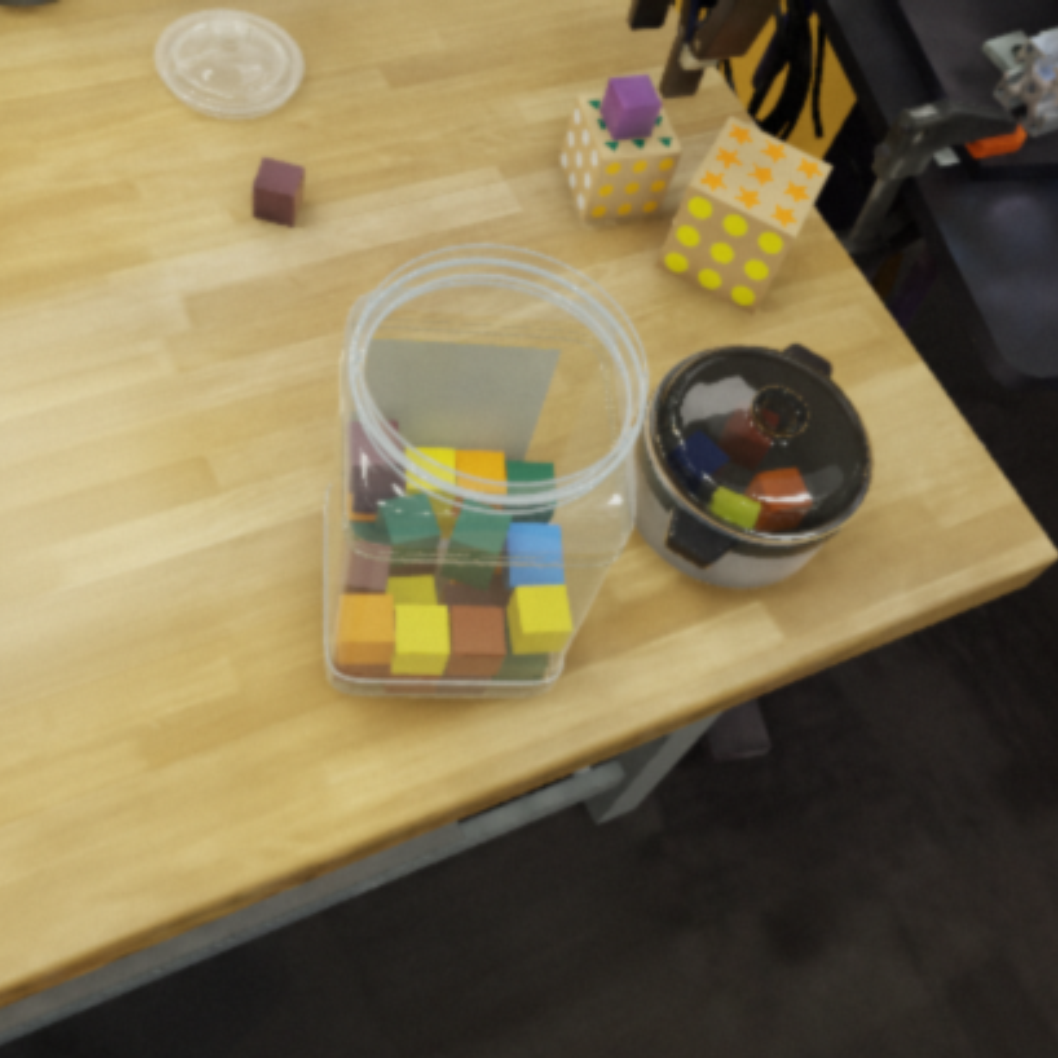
What gripper opening do I need for the clear round plastic lid at <208, 68>?
A: 5.3 in B: 2.6 in C: 3.7 in
Answer:
C
Work out how far the clear round plastic lid at <208, 68> is from the camera's viewpoint.
A: 29.9 in B: 9.3 in C: 16.7 in
Answer:
A
The transparent pot lid at <743, 469> or the beige patterned cube at <624, 179>, farther from camera?
A: the transparent pot lid B: the beige patterned cube
Answer:
B
I need the width of the big wooden puzzle cube at <733, 179>.
A: 2.7 in B: 1.7 in
Answer:
A
Can the hand, opened 2 in, get around the transparent pot lid at <743, 469>?
A: No B: Yes
Answer:
A
